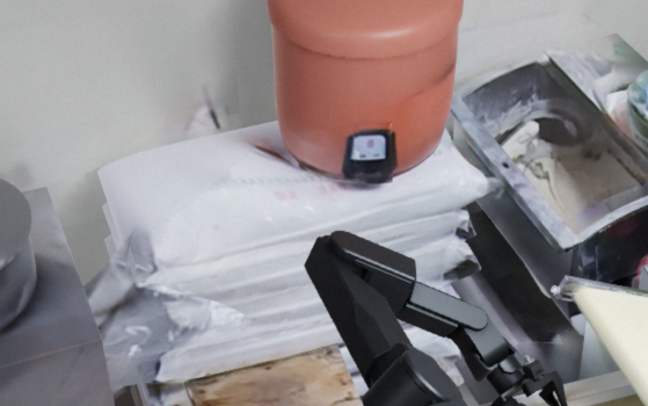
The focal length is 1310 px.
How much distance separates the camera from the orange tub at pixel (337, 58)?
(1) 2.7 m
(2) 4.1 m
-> 1
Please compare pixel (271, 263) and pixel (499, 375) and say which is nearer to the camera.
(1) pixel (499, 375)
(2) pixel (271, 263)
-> 1
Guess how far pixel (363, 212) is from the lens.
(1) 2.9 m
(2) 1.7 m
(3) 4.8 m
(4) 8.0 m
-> 1
